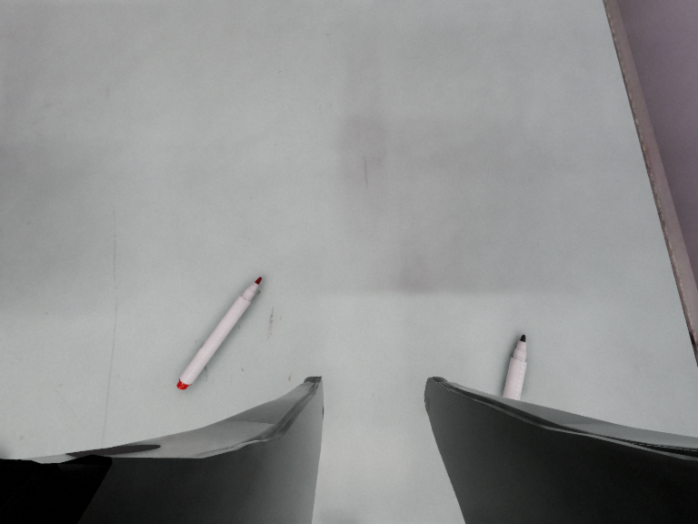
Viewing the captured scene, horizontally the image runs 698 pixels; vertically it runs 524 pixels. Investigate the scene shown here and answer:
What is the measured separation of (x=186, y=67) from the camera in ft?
0.707

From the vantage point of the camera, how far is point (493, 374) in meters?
0.169

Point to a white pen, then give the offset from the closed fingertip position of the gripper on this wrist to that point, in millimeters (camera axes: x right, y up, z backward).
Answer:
(510, 387), offset (98, -43, -69)

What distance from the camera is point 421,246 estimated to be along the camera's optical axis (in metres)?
0.186

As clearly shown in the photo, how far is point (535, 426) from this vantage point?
41 mm

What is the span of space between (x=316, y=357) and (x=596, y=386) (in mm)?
200

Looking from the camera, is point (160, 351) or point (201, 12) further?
point (201, 12)

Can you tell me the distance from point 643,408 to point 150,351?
13.81 inches

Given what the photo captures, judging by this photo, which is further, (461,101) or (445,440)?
(461,101)

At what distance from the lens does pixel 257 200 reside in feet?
0.630

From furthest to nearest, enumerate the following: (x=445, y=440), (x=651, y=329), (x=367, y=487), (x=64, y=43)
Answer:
(x=64, y=43)
(x=651, y=329)
(x=367, y=487)
(x=445, y=440)

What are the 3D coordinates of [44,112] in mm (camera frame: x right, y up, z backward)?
(-263, 129, -205)

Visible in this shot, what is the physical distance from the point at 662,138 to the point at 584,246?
7.24 inches

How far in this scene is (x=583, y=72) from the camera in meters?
0.219

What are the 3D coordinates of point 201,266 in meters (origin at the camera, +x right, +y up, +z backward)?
(-0.113, -0.003, -0.182)

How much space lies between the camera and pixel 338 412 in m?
0.164

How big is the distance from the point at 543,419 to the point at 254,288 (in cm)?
16.6

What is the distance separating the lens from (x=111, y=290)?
6.99 inches
